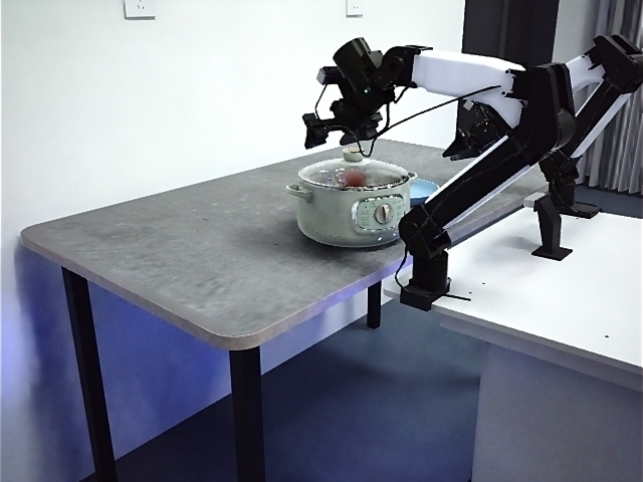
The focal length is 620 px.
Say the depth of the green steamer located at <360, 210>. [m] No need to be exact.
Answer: 1.2
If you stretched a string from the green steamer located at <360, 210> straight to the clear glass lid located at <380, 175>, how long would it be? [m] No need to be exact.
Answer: 0.1
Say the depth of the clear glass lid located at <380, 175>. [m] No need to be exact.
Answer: 1.3
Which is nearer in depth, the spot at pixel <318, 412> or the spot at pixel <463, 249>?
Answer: spot at pixel <463, 249>
